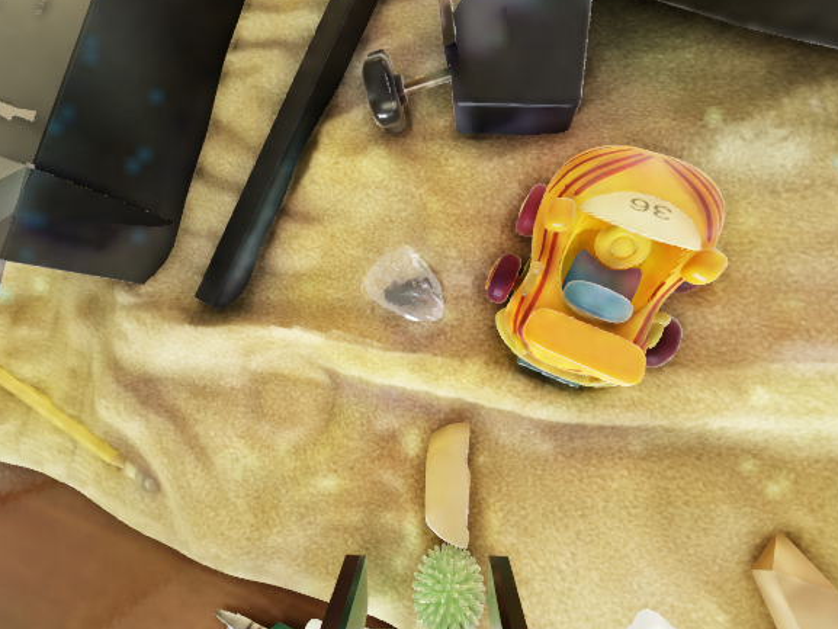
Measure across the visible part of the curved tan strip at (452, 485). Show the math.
Physical size ≈ 2.3 cm
Opposite edges: (425, 485), (468, 485)
Apparent size = 468 - 425 = 43 px
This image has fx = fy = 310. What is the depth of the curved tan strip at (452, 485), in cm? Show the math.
Depth = focal length × physical size / apparent size = 310 × 2.3 / 43 = 16.6 cm
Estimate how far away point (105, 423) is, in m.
0.21
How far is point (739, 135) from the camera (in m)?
0.16
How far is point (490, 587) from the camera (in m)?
0.10
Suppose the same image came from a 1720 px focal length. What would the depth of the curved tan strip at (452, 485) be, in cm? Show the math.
Depth = focal length × physical size / apparent size = 1720 × 2.3 / 43 = 92.0 cm
